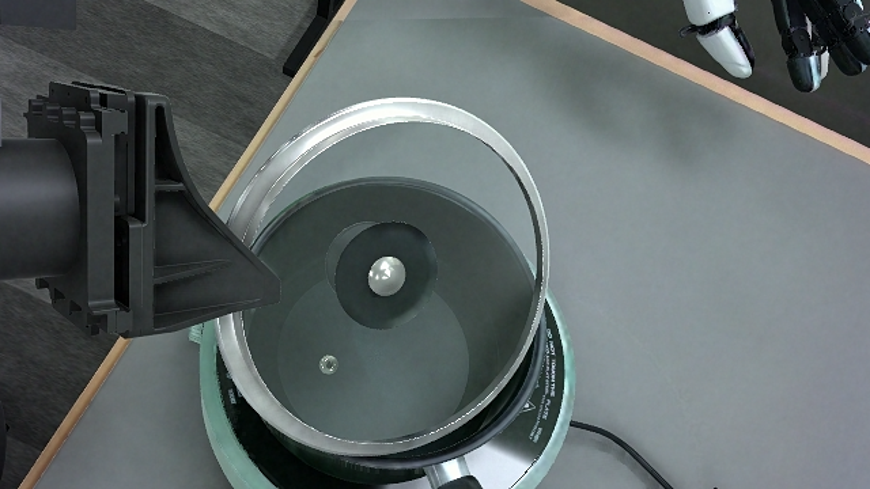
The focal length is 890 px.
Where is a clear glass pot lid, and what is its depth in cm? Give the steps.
Location: (462, 250)
Endpoints: (361, 456), (406, 98)
Apparent span = √((406 - 361)² + (456 - 98)²) = 361 px
Real span ≈ 19.3 cm
Distance from the camera = focal length · real span / apparent span = 890 · 19.3 / 361 = 47.6 cm
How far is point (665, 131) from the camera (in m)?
0.852
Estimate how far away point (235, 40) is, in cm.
175.7
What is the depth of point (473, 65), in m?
0.843
